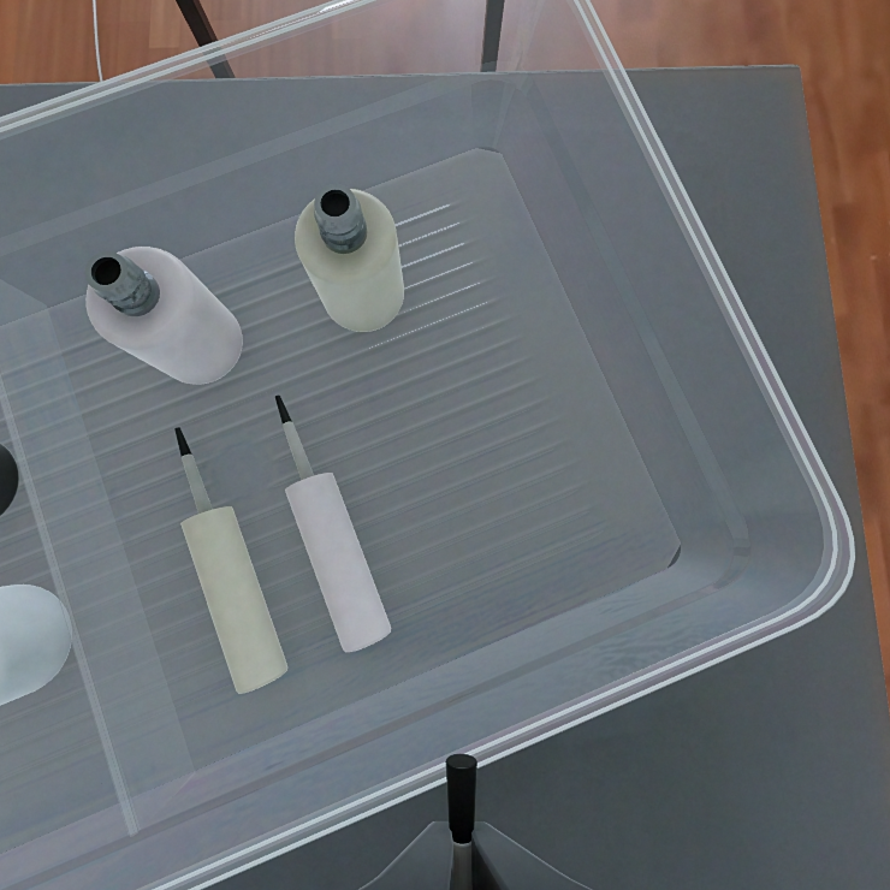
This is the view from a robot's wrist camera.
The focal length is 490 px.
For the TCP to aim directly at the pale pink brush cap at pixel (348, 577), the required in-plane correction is 3.0 centimetres to the left and 3.6 centimetres up.
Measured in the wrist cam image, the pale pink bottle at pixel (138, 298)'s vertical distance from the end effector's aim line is 11.1 centimetres up.
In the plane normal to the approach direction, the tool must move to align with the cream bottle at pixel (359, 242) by 2.5 centimetres to the left and 12.9 centimetres up.
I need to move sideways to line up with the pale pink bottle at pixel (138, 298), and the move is 8.3 centimetres to the left.
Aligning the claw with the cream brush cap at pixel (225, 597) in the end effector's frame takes 6.7 centimetres to the left and 3.0 centimetres up.
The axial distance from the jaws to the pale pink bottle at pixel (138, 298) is 4.2 centimetres.
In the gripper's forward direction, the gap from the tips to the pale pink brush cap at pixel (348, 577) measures 7.0 centimetres.
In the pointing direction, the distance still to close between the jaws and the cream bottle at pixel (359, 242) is 4.5 centimetres.
